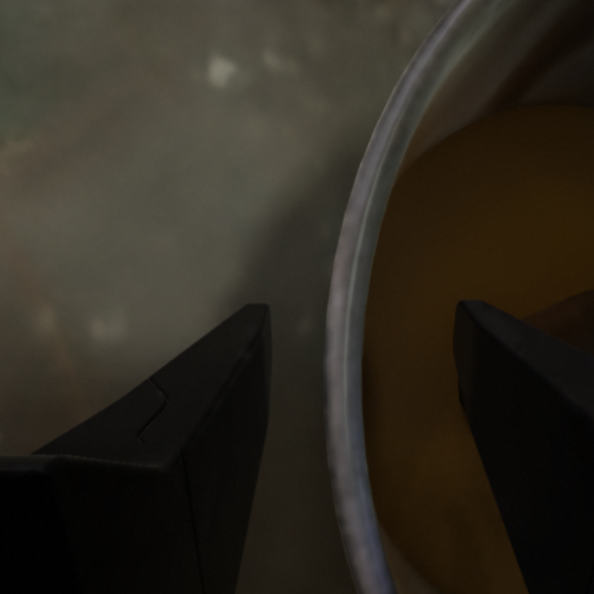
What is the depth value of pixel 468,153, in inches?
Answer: About 6.3 in
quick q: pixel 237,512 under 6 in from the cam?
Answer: Yes
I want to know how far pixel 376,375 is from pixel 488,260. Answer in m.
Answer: About 0.043 m
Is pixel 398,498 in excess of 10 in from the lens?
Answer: No
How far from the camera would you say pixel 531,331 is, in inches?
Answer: About 3.5 in
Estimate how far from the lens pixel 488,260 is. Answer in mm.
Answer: About 159 mm
